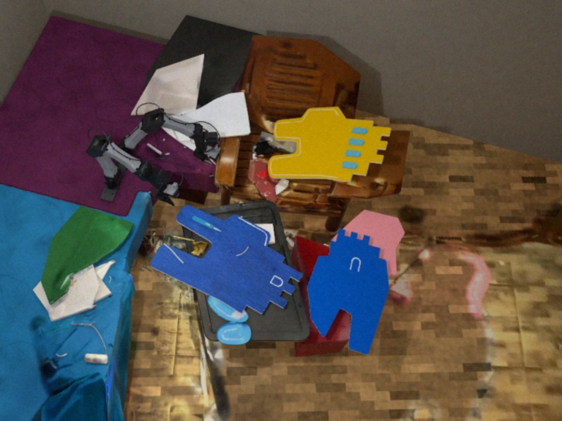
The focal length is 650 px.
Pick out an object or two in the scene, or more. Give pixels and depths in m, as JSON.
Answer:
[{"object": "green sheet", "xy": [81, 234], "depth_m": 3.264}, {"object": "large off-white sheet", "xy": [183, 77], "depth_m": 3.806}, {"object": "blue foam cutout", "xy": [342, 283], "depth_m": 3.447}, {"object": "black plastic tray", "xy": [282, 320], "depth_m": 3.295}, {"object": "yellow foam cutout", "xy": [330, 150], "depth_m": 3.617}]

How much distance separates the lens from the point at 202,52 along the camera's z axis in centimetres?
392.1

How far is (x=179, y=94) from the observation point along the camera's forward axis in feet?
12.295

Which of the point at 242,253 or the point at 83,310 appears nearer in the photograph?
the point at 83,310

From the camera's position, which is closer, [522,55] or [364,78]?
[522,55]

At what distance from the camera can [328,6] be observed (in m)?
3.706

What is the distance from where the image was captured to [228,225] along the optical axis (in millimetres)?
3470

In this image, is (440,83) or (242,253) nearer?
(242,253)

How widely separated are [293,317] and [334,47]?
5.633 feet

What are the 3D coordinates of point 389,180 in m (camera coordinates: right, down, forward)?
(0.608, -0.170, 3.616)

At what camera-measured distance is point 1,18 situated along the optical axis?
12.474 feet

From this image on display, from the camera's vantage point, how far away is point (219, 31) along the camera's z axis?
13.139 ft

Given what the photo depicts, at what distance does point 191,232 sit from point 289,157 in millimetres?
728

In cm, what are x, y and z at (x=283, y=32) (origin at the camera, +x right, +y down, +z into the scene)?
(1.6, -109.7, 398.0)

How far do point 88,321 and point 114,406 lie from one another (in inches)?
17.51

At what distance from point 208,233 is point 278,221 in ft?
1.275

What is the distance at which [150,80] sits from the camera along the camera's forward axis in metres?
3.771

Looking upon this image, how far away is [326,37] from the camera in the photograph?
3931mm
